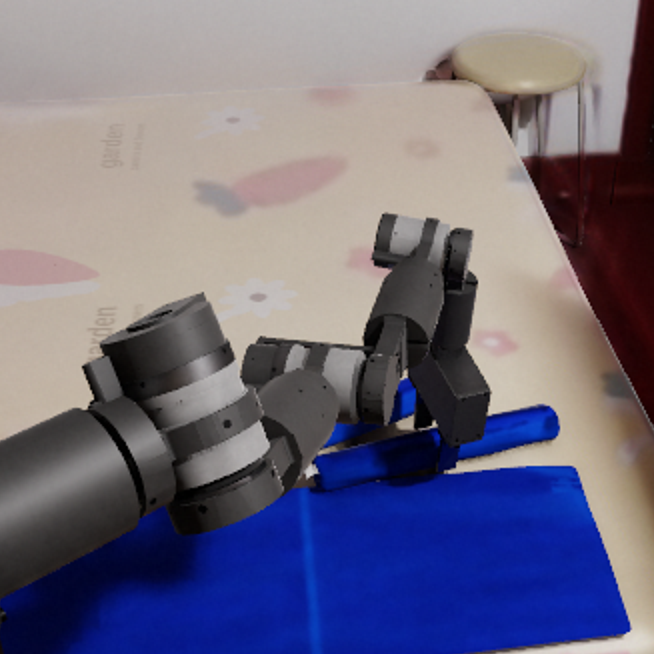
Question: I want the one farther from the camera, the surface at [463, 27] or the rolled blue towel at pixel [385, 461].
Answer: The surface at [463, 27]

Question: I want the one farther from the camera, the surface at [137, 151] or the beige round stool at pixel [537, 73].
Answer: The beige round stool at pixel [537, 73]

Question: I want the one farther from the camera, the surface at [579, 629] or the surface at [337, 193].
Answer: The surface at [337, 193]

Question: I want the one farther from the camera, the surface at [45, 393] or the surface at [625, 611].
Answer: The surface at [45, 393]

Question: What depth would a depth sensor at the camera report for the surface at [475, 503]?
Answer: ~5.2 feet

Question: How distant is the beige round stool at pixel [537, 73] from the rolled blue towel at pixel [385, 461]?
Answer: ~4.8 feet

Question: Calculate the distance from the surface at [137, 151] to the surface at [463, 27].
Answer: ~3.3 feet

